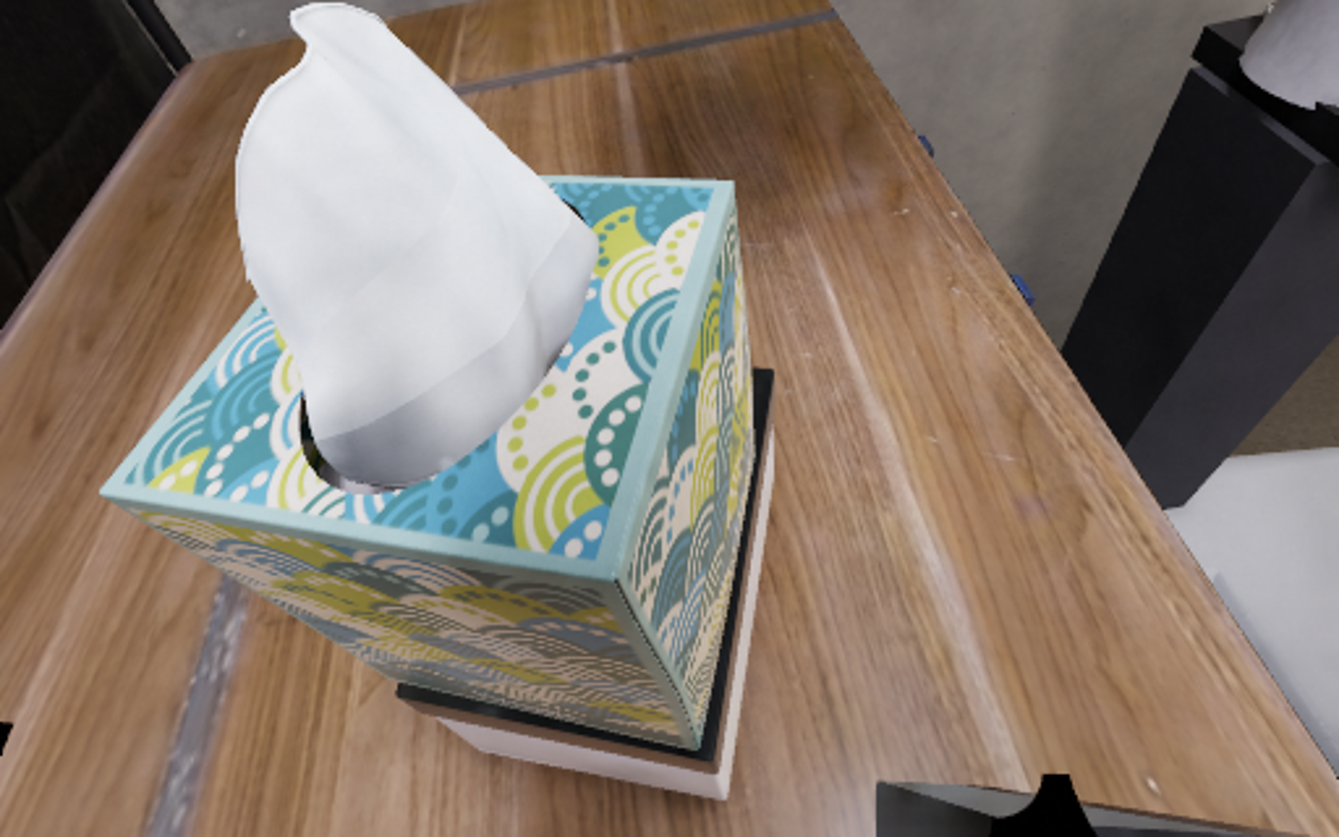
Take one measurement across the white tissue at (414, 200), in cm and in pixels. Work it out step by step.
True size ≈ 5.7 cm
Edges: (281, 334), (487, 128)
Apparent size = sqrt((487 - 281)^2 + (334 - 128)^2) = 291 px
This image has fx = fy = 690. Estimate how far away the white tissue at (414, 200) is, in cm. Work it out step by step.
Depth = focal length * true size / apparent size = 690 * 5.7 / 291 = 13.5 cm
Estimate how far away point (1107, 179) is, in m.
1.14
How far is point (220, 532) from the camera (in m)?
0.14
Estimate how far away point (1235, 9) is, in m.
0.94
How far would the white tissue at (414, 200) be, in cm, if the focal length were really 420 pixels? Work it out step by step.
Depth = focal length * true size / apparent size = 420 * 5.7 / 291 = 8.2 cm
